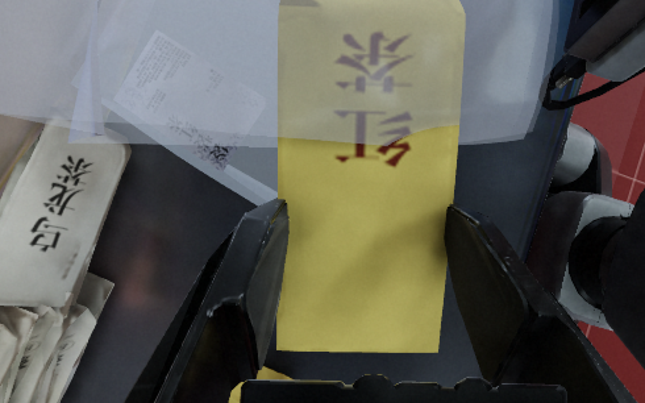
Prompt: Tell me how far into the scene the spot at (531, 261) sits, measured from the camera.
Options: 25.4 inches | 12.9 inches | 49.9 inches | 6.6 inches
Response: 12.9 inches

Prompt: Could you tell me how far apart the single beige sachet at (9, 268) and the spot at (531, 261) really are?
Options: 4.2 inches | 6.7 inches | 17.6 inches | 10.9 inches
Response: 17.6 inches

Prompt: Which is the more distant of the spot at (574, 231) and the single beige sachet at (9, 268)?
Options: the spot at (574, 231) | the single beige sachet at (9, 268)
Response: the spot at (574, 231)

